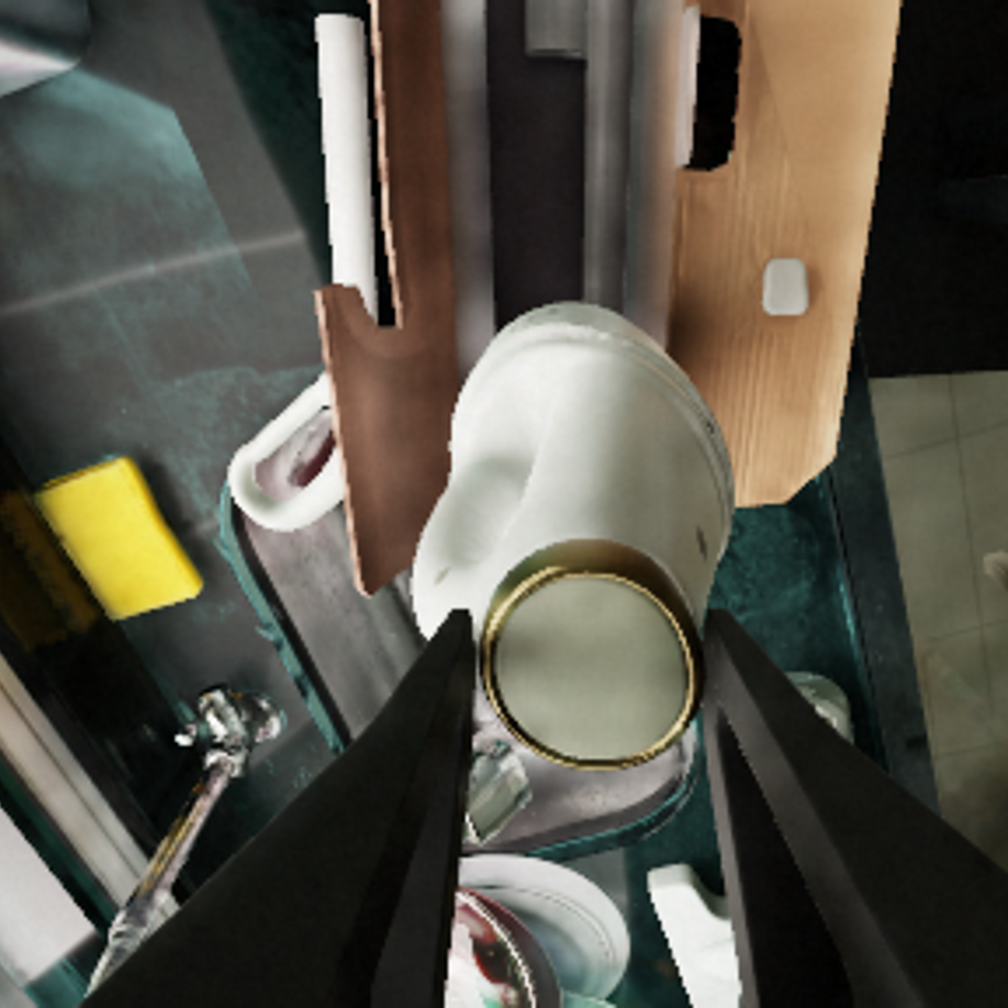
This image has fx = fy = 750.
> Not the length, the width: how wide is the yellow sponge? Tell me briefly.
About 7.3 cm.
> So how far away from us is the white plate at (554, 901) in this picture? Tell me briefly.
Roughly 69.0 cm from the viewpoint.
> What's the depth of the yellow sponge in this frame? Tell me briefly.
Around 54.5 cm.
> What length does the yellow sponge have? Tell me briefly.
It measures roughly 11.0 cm.
